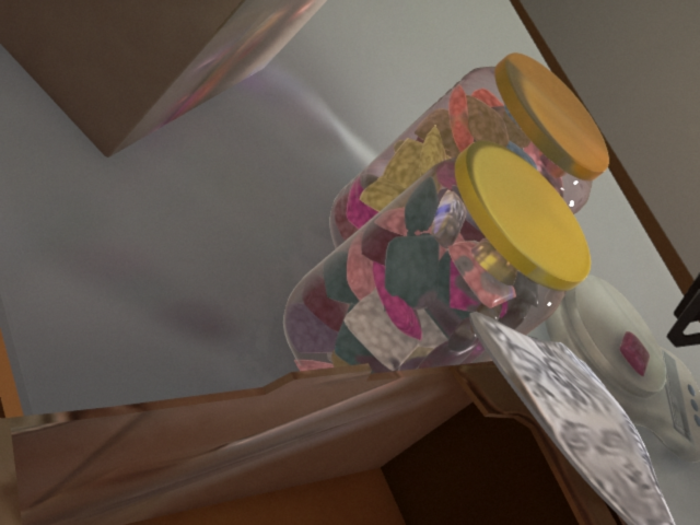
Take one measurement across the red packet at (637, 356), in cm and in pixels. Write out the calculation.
Actual span ~ 3.5 cm
Edge pixels: (623, 338), (646, 367)
Span in the image = sqrt((646 - 623)**2 + (367 - 338)**2) = 37 px
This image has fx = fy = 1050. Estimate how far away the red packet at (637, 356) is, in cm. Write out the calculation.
Depth = focal length * actual span / span in the image = 1050 * 3.5 / 37 = 99.3 cm
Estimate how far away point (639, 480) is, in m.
0.599
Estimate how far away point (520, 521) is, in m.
0.656
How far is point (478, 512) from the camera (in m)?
0.677
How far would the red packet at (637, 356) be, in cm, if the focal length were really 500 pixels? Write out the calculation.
Depth = focal length * actual span / span in the image = 500 * 3.5 / 37 = 47.3 cm
